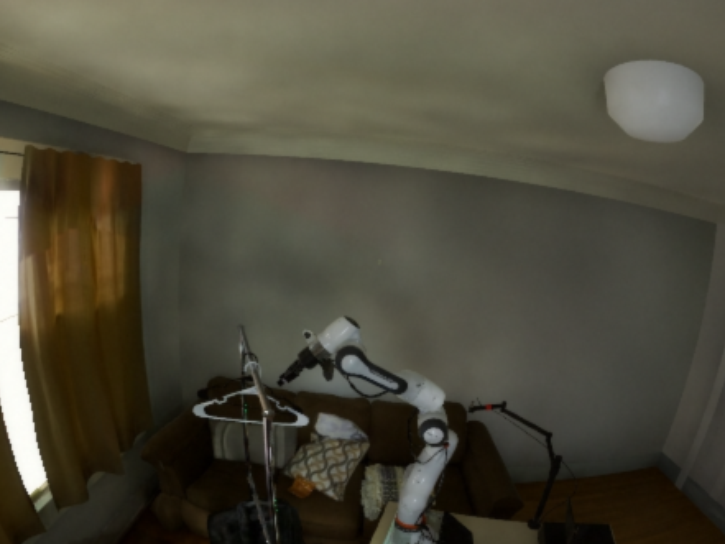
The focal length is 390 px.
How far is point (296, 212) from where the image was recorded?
2.674m

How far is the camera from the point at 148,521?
2038mm

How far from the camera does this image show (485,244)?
2641mm

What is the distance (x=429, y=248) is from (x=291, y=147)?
3.983 feet

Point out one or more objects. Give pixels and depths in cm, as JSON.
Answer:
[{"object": "clothes rack", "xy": [257, 378], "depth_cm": 112.7}, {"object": "brown curtain", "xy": [69, 375], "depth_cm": 141.8}, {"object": "wavy patterned pillow", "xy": [327, 457], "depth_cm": 223.7}]

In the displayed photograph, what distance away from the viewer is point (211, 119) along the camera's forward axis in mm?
2178

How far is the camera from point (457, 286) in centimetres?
269.4

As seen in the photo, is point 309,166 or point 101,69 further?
point 309,166

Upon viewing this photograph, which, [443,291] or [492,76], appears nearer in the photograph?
[492,76]

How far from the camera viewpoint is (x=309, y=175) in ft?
8.635

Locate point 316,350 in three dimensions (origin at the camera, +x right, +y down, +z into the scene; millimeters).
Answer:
(-158, 270, 1296)

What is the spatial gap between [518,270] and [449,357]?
32.38 inches

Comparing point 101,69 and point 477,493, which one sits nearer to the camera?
point 101,69

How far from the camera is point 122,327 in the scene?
1.820 meters

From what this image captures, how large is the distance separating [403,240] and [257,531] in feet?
6.707

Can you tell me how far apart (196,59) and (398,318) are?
2.108m

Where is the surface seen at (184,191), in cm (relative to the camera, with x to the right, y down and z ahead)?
(-136.1, -60.6, 269.0)

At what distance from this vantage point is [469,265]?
2.669 m
